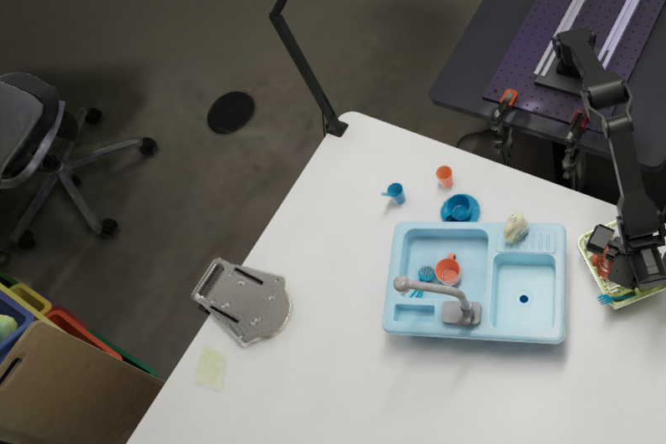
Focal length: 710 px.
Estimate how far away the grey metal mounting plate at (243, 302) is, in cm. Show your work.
Actual span ≈ 17.0 cm
Opposite edges: (226, 329), (265, 271)
Apparent span = √((265 − 226)² + (329 − 271)²) = 70 px
Depth = focal length × actual span ÷ apparent span = 710 × 17.0 ÷ 70 = 172.4 cm
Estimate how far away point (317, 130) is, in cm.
284.1
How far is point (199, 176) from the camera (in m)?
2.886
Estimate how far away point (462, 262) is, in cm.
165.4
